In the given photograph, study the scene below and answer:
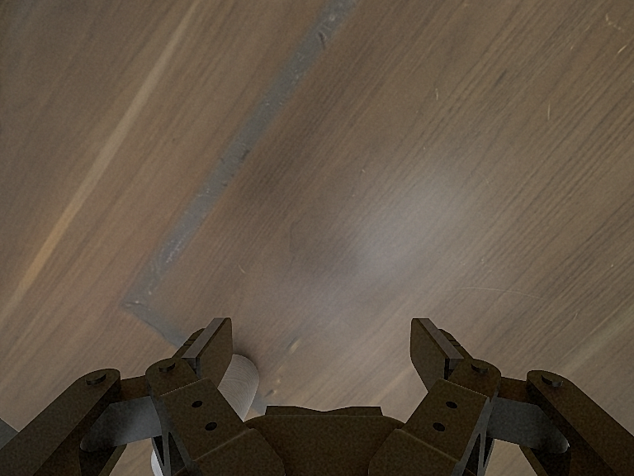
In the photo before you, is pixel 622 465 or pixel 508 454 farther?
pixel 508 454

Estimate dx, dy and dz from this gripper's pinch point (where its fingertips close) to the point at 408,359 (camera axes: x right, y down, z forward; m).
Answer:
(0.084, 0.068, 0.132)

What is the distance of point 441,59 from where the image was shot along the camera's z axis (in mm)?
237

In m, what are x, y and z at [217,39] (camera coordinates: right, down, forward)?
(-0.083, -0.166, 0.249)

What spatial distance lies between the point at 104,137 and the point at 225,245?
0.481ft

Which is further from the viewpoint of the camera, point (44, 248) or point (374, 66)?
point (44, 248)

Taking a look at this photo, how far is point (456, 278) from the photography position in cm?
26.3

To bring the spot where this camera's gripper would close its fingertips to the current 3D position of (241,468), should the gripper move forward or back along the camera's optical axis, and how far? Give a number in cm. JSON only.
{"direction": "back", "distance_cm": 9.4}

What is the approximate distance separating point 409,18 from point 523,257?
0.715 ft

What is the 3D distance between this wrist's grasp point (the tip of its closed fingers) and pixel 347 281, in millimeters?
128

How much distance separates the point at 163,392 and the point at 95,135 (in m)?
0.281

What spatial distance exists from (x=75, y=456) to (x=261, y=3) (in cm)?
29.7

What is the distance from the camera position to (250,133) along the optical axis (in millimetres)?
258

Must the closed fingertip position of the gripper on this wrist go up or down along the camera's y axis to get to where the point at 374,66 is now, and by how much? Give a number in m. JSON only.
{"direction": "up", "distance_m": 0.185}

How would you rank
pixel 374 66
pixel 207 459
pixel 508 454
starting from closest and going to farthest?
pixel 207 459 < pixel 374 66 < pixel 508 454

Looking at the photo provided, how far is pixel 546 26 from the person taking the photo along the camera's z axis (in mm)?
227

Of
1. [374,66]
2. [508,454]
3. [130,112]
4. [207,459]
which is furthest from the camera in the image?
[508,454]

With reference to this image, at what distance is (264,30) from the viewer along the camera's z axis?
24.4 centimetres

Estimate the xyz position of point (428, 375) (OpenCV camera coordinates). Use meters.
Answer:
(0.044, 0.055, 0.118)

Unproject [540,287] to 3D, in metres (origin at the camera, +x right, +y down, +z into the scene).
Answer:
(0.194, 0.043, 0.258)

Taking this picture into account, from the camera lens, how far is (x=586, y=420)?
74mm

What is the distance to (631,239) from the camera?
0.806 ft

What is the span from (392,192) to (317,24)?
14.9 centimetres

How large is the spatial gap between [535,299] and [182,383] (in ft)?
0.946

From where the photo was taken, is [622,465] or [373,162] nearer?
[622,465]

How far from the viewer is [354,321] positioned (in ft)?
0.910

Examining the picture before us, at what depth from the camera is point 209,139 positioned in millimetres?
262
